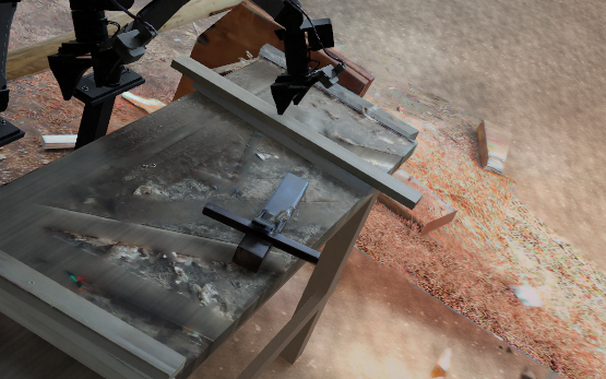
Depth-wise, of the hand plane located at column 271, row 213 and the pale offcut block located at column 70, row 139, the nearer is the hand plane.
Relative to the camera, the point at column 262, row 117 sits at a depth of 228 cm.
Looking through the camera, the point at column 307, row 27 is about 215 cm away.
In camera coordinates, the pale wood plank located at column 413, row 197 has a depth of 219 cm.
